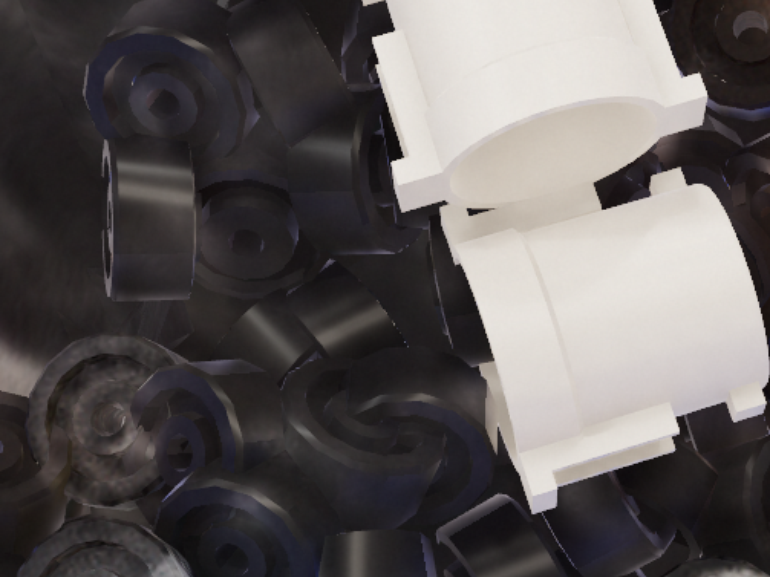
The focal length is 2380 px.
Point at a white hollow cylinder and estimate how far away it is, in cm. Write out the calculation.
Pixel: (551, 285)
Edge pixels: (573, 186), (656, 457)
Apparent size = √((656 − 573)² + (457 − 186)²) = 283 px
True size ≈ 4.5 cm
Distance = focal length × true size ÷ apparent size = 2380 × 4.5 ÷ 283 = 37.8 cm
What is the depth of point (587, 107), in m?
0.389
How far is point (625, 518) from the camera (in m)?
0.403
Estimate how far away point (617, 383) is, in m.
0.368
